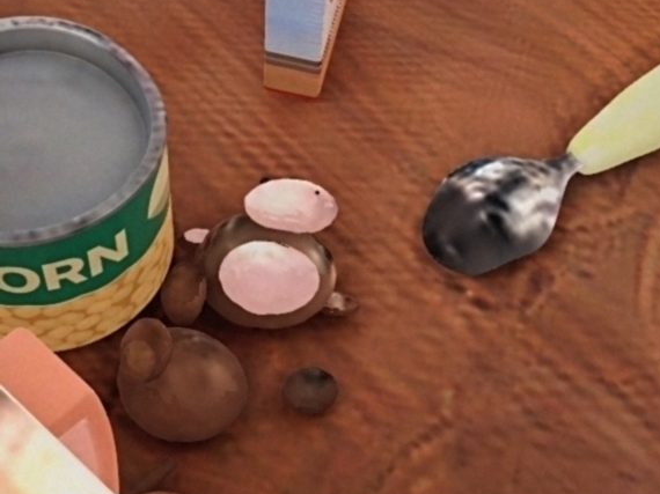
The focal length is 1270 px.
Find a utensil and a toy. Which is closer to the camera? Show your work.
Utensil: pixel (468, 213), depth ≈ 34.7 cm
Toy: pixel (290, 281), depth ≈ 30.6 cm
Compare the depths: 30.6 < 34.7
Closer to the camera: toy
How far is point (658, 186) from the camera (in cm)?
37.1
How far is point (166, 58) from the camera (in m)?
0.379
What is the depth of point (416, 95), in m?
0.380
